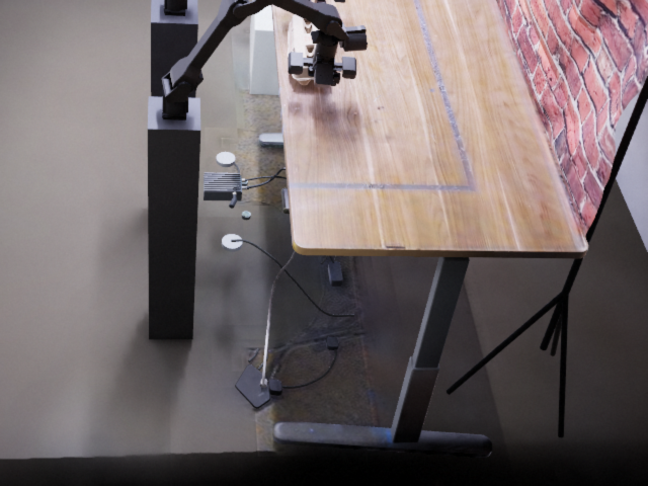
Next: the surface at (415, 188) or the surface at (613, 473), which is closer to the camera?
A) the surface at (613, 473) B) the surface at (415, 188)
B) the surface at (415, 188)
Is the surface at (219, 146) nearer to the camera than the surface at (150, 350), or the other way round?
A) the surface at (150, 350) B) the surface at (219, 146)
A) the surface at (150, 350)
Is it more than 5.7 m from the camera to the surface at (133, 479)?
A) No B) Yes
A) No
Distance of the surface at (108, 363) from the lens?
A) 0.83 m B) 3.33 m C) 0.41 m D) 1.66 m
B) 3.33 m
